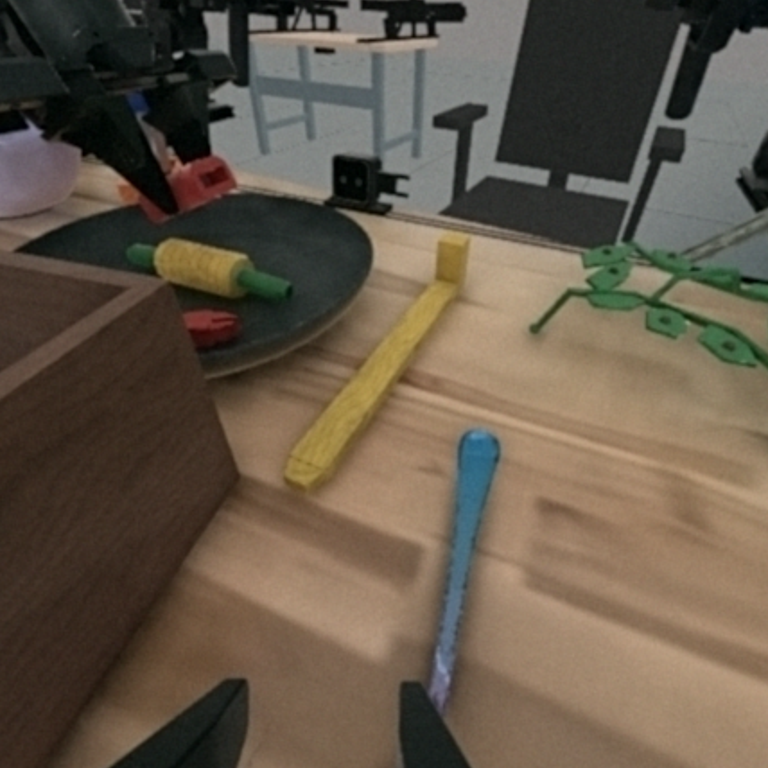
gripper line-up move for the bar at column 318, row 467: 2.6 centimeters to the left, 1.8 centimeters up
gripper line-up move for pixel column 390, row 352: 0.4 centimeters to the right, 7.3 centimeters up
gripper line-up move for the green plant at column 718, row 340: 18.6 centimeters to the right, 7.9 centimeters up
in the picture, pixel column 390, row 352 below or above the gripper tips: above
